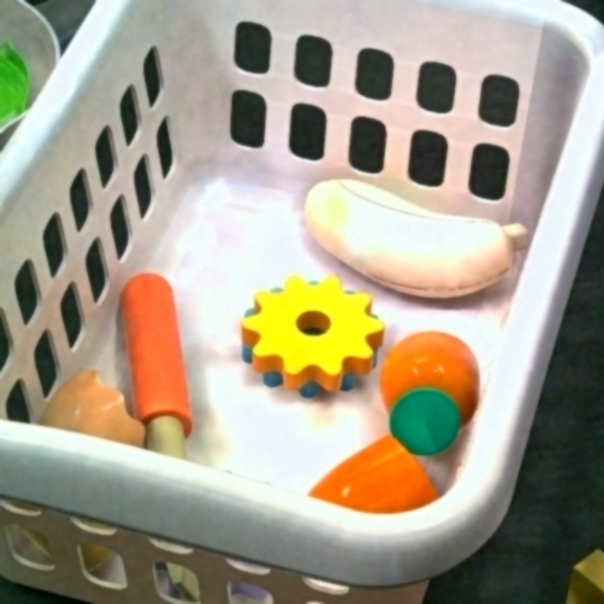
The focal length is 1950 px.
- Set the gripper width for the toy banana: how wide is it?
- About 1.3 inches, judging by the image.
- What's the physical length of the toy banana?
- Approximately 3.3 inches.
